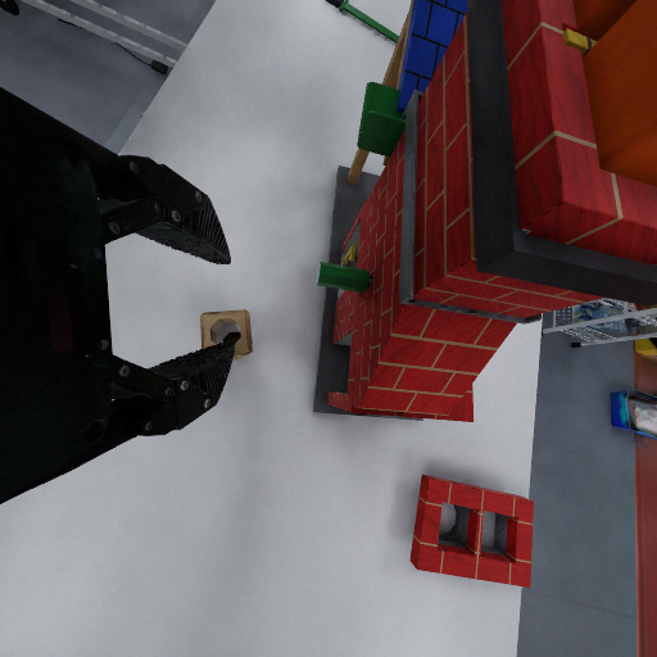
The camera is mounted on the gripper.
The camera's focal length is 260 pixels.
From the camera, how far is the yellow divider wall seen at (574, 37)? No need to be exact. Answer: 8 cm
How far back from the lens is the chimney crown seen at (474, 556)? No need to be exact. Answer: 27 cm
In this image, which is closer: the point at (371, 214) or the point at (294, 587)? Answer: the point at (371, 214)
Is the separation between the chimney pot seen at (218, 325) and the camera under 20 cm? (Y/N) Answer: N
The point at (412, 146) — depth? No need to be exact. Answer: 15 cm
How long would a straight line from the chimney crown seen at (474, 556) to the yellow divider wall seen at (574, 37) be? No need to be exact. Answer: 38 cm
